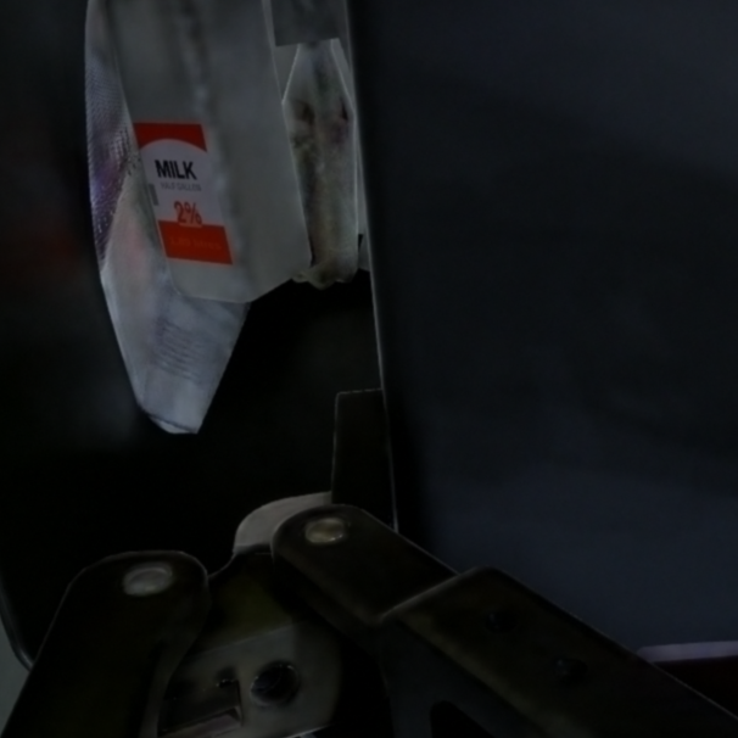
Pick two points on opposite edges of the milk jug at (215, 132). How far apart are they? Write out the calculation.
Actual span ≈ 10.6 cm
Edge pixels: (137, 147), (284, 119)
Span in the image = √((284 - 137)² + (147 - 119)²) = 150 px
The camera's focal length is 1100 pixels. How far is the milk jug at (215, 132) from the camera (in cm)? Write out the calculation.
Depth = focal length × actual span / span in the image = 1100 × 10.6 / 150 = 77.7 cm
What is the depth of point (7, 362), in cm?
58.9
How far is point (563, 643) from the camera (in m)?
0.090
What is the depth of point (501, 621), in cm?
9.5
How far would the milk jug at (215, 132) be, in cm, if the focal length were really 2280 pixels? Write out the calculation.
Depth = focal length × actual span / span in the image = 2280 × 10.6 / 150 = 161.1 cm
